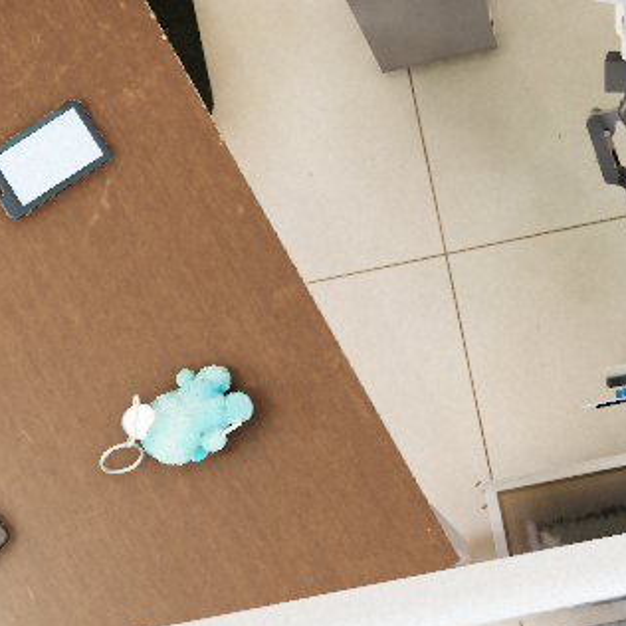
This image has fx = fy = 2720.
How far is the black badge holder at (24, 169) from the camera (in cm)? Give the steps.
Physical size: about 6.8 cm
Opposite edges: (15, 134), (54, 196)
Size in the image = sqrt((54 - 15)^2 + (196 - 134)^2) = 73 px
Depth = focal length * physical size / size in the image = 2720 * 6.8 / 73 = 253.4 cm
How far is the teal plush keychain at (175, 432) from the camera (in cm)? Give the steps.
Physical size: about 6.3 cm
Opposite edges: (156, 398), (190, 459)
Size in the image = sqrt((190 - 156)^2 + (459 - 398)^2) = 70 px
Depth = focal length * physical size / size in the image = 2720 * 6.3 / 70 = 244.8 cm
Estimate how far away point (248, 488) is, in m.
2.450
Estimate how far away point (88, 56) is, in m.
2.505
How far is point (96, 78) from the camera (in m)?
2.502
